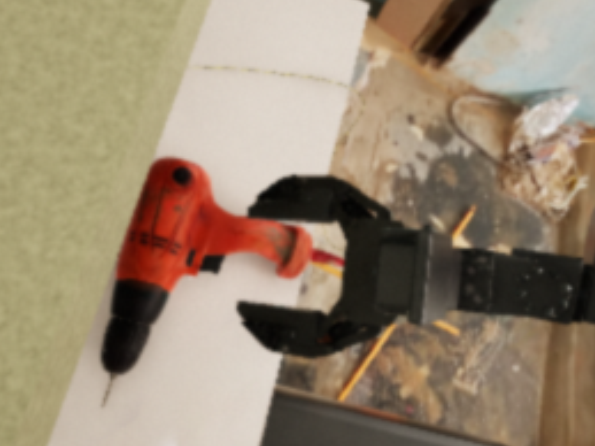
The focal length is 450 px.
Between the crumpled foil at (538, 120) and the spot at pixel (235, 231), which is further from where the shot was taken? the crumpled foil at (538, 120)
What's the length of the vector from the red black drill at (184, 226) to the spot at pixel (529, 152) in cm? 118.9 centimeters
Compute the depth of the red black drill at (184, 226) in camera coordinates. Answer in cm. 48.8 centimeters
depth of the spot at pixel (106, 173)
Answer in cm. 16.3 centimeters
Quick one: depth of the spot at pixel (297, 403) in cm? 80.0 centimeters
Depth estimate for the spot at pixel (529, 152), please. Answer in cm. 131.9 centimeters
